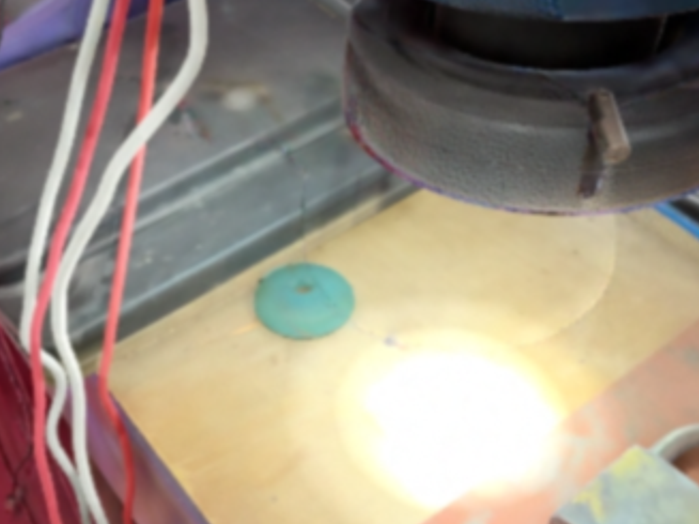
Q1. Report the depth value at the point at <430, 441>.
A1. approximately 288 mm

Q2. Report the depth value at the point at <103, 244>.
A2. approximately 324 mm

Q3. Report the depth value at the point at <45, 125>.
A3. approximately 366 mm

